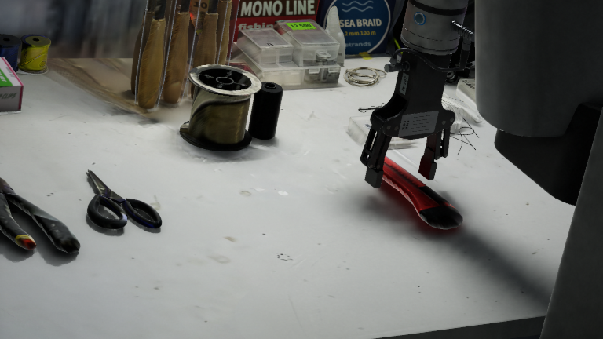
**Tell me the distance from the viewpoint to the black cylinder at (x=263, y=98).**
1.9 m

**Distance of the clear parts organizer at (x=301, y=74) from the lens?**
2.0 m

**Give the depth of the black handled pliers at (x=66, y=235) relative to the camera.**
1.6 m

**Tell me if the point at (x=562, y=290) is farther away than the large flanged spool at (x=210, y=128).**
No

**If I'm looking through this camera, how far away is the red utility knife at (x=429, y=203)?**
1.8 m

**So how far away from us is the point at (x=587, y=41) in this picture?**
1.4 m

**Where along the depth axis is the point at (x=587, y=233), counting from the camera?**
1.5 m

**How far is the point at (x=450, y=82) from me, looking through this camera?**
2.1 m

